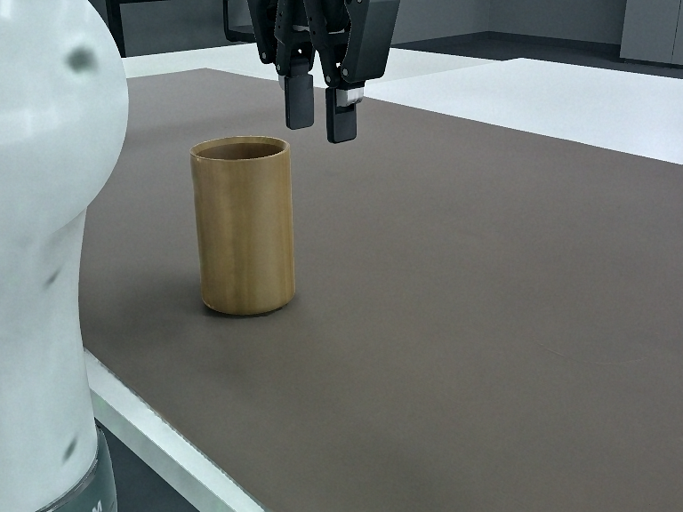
Along the camera's viewing axis, the brown bamboo cup at (249, 242) is 602 mm out.
From the image, the width of the brown bamboo cup at (249, 242) is estimated at 78 mm.
Tip to tip, the brown bamboo cup at (249, 242) measures about 153 mm.
